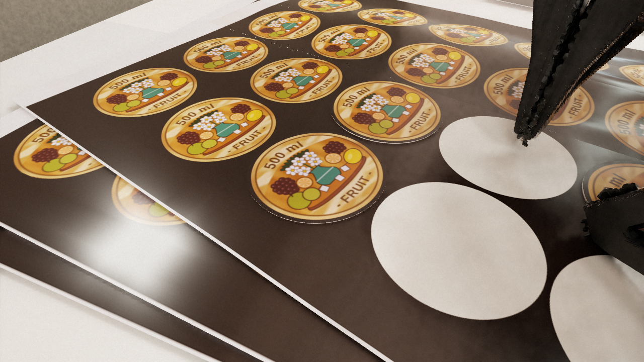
Give the depth of the sticker located at [313, 188] relative to the camera. Use mm.
Answer: Depth: 155 mm.
Please tell me the depth of pixel [124, 105] as seen from the camera. Use mm.
Answer: I'd say 206 mm.
Estimate the camera's range to pixel [81, 182]. Use mm.
Answer: 161 mm, roughly.
Taking depth into account, what's the distance between pixel [434, 60] and the sticker located at [313, 188] in mm?
Answer: Approximately 148 mm.
I want the depth gap: how far behind pixel [434, 60] is pixel [300, 16] in mm?
Answer: 65 mm, approximately.
Which is the more distant of pixel [163, 263] and pixel [366, 129]?
Answer: Pixel [366, 129], I'd say.
Can you measure pixel [163, 263] to pixel [530, 257] in mm?
Answer: ~134 mm
